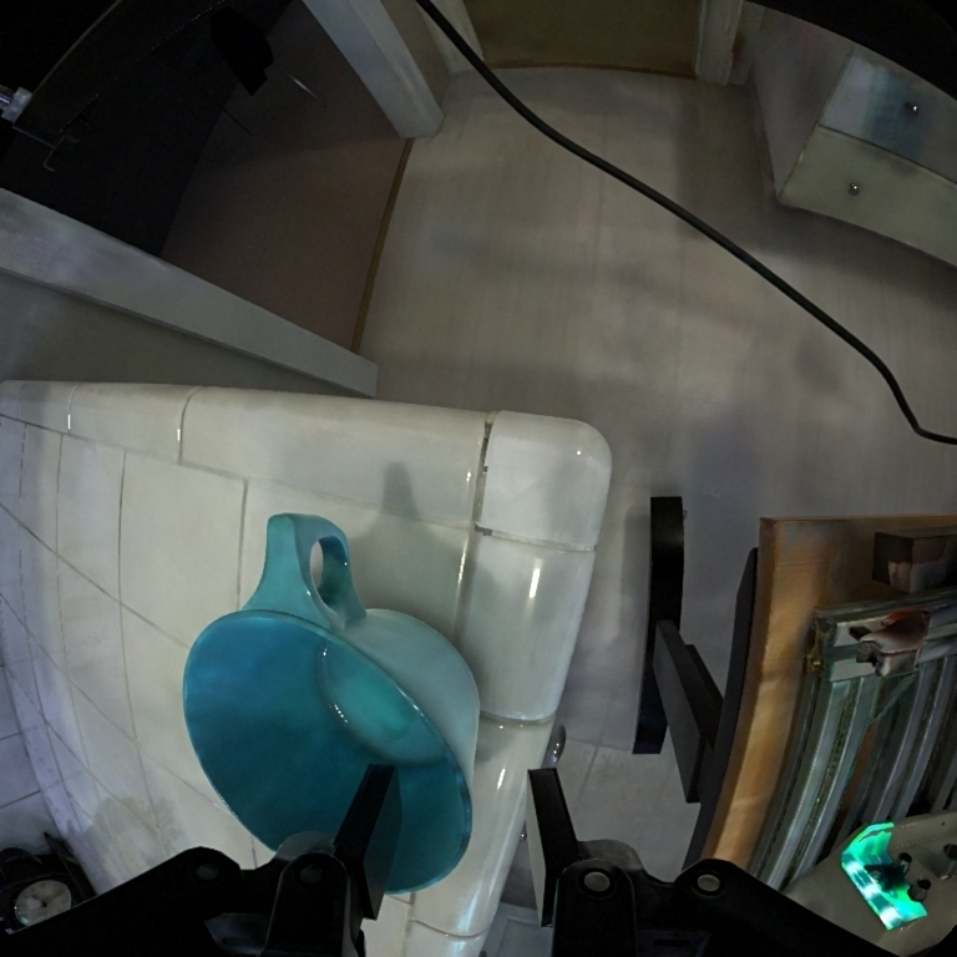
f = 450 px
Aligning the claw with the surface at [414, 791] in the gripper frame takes 1.9 cm to the left and 3.2 cm down.
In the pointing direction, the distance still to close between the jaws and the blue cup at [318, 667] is 6.6 cm.
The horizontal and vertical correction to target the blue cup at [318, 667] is 6.0 cm to the left and 0.7 cm up.
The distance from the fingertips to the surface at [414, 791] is 5.5 cm.
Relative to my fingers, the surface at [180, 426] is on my left.
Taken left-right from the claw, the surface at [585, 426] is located 4.1 cm to the right.
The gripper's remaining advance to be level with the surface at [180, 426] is 9.1 cm.
